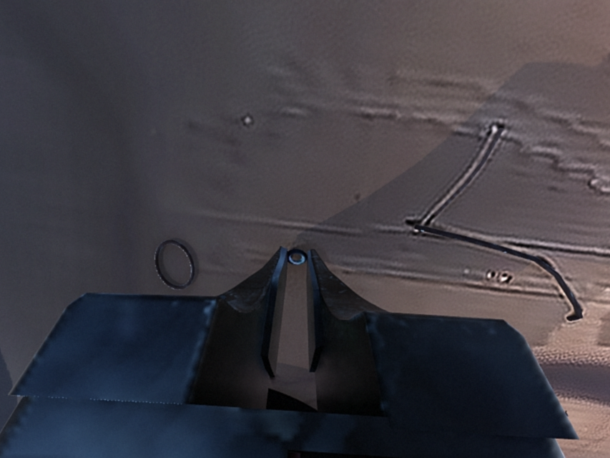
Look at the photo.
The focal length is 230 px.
Give me the range from the camera to the black wire @ 477,241.
A) 75 millimetres B) 630 millimetres C) 310 millimetres D) 153 millimetres
D

Give me the range from the camera to the bent wire @ 469,179.
A) 146 millimetres B) 241 millimetres C) 660 millimetres D) 399 millimetres
A

Give me the range from the camera to the thin dark ring @ 161,277.
A) 152 millimetres B) 35 millimetres C) 17 millimetres D) 73 millimetres
A

Give me the range from the camera to the spot at 175,436. [mm]
22 millimetres

Give me the range from the camera to the spot at 407,330.
A) 30 millimetres B) 49 millimetres C) 80 millimetres D) 130 millimetres
A

Give me the range from the camera to the spot at 519,381.
A) 15 millimetres B) 27 millimetres
B

What depth does the camera see the spot at 388,350 at?
A) 28 millimetres B) 42 millimetres
A

What distance is the spot at 112,437 from the camera at (mm)?
22 millimetres

